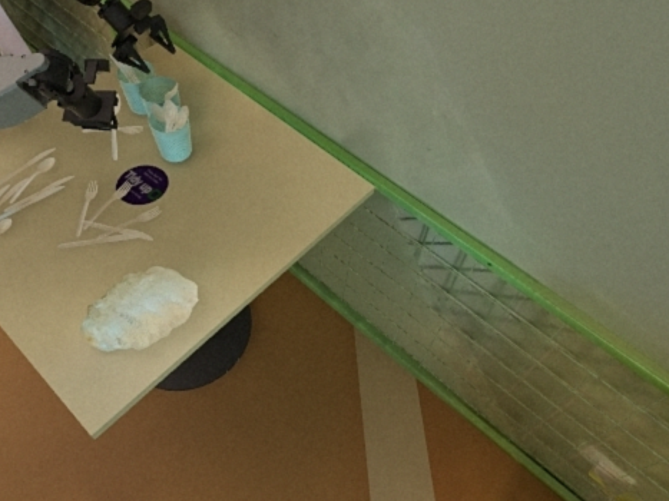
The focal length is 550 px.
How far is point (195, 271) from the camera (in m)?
1.16
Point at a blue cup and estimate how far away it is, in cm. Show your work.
Position in the image: (179, 148)
Edge pixels: (154, 137), (190, 137)
Apparent size = 190 − 154 = 36 px
Actual size ≈ 8.1 cm
Distance from the camera = focal length × actual size / apparent size = 550 × 8.1 / 36 = 123.8 cm
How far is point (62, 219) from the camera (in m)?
1.22
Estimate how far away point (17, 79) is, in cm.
91.4
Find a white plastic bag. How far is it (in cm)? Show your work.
Position in the image: (139, 317)
Edge pixels: (118, 283), (160, 338)
Apparent size = √((160 − 118)² + (338 − 283)²) = 69 px
Actual size ≈ 14.0 cm
Distance from the camera = focal length × actual size / apparent size = 550 × 14.0 / 69 = 111.6 cm
